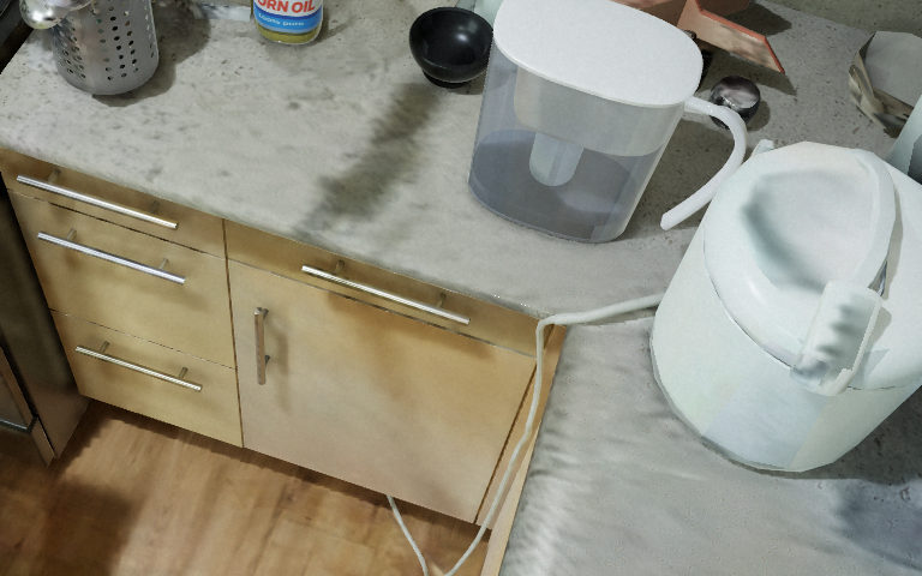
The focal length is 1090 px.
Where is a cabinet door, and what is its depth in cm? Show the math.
Pixel: (396, 418)
Edge pixels: (235, 350), (505, 440)
Span in the image = √((505 - 235)² + (440 - 350)²) = 285 px
True span ≈ 41.0 cm
Depth = focal length · true span / span in the image = 1090 · 41.0 / 285 = 156.8 cm
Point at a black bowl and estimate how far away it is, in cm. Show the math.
Pixel: (461, 43)
Edge pixels: (442, 87), (455, 7)
Span in the image = √((455 - 442)² + (87 - 7)²) = 81 px
True span ≈ 10.2 cm
Depth = focal length · true span / span in the image = 1090 · 10.2 / 81 = 137.3 cm
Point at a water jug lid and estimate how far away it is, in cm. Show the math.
Pixel: (593, 65)
Edge pixels: (497, 14), (699, 79)
Span in the image = √((699 - 497)² + (79 - 14)²) = 212 px
True span ≈ 21.0 cm
Depth = focal length · true span / span in the image = 1090 · 21.0 / 212 = 108.0 cm
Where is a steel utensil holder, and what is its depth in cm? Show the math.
Pixel: (94, 54)
Edge pixels: (53, 55), (156, 40)
Span in the image = √((156 - 53)² + (55 - 40)²) = 104 px
True span ≈ 11.5 cm
Depth = focal length · true span / span in the image = 1090 · 11.5 / 104 = 120.5 cm
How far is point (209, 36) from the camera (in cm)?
135.1
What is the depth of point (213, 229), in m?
1.319
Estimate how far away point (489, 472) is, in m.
1.652
